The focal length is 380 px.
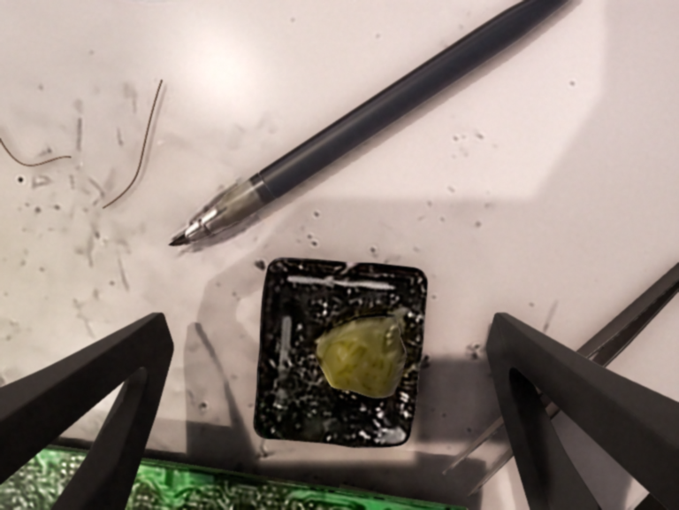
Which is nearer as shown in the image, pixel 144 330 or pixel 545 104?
pixel 144 330

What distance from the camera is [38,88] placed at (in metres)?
0.115

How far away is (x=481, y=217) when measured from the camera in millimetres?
117

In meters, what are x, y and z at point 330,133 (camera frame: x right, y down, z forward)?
(-0.003, -0.034, 0.107)

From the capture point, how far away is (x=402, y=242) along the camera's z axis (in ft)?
0.386

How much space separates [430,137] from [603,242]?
63 mm

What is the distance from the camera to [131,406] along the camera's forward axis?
9.2 centimetres

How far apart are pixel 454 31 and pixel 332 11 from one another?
37 mm

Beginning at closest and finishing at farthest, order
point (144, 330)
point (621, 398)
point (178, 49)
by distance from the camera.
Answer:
point (621, 398), point (144, 330), point (178, 49)

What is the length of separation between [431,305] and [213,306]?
2.69 inches

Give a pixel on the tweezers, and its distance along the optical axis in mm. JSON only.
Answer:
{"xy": [629, 324], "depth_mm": 113}

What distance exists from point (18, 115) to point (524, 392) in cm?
16.4

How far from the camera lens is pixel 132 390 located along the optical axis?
9.4 centimetres

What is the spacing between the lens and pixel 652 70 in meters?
0.115

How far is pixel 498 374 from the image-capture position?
102 millimetres

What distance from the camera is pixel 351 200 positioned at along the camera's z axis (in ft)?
0.383

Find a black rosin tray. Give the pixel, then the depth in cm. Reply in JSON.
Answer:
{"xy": [325, 338], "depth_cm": 11.1}

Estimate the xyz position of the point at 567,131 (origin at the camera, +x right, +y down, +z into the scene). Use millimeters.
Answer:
(69, -38, 116)

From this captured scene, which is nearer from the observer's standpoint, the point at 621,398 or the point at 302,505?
the point at 621,398
